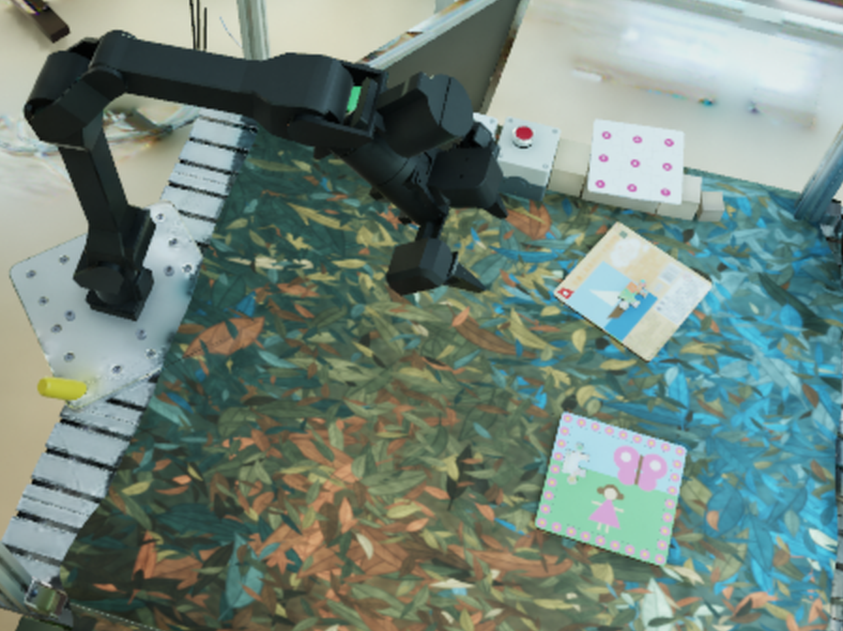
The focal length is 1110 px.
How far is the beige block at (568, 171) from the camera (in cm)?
143.9
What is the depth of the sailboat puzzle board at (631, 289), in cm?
138.8
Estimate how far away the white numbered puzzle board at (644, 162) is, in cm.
142.0
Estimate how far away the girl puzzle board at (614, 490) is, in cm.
123.6
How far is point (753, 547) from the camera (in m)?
1.242
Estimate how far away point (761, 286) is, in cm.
141.5
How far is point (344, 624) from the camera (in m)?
1.198
